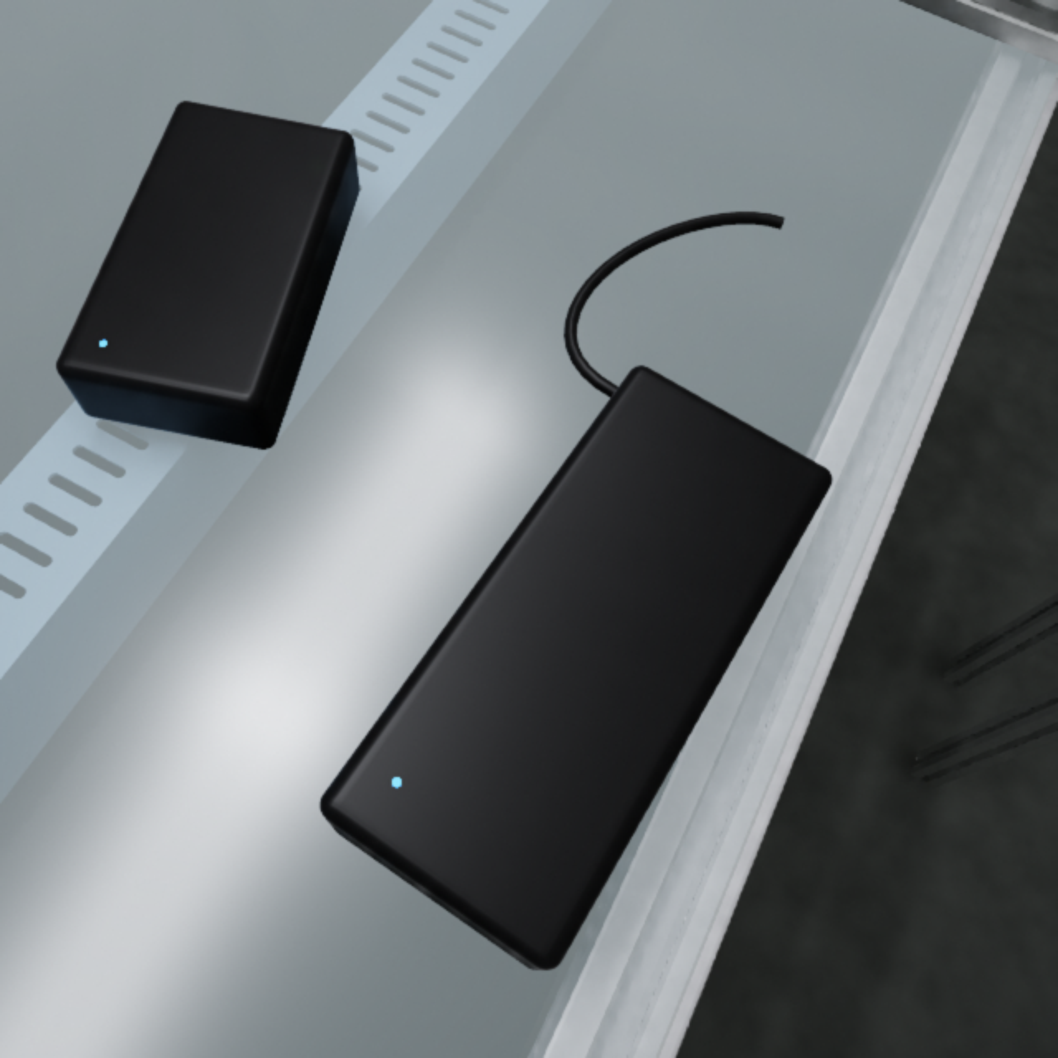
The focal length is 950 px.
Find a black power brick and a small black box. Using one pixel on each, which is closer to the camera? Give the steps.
Black power brick: at (552, 624), depth ~ 23.7 cm
Small black box: at (172, 356), depth ~ 27.1 cm
Compare the depths: 23.7 < 27.1
Closer: black power brick
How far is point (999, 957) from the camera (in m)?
0.989
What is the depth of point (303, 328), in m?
0.296
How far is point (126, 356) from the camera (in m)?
0.269
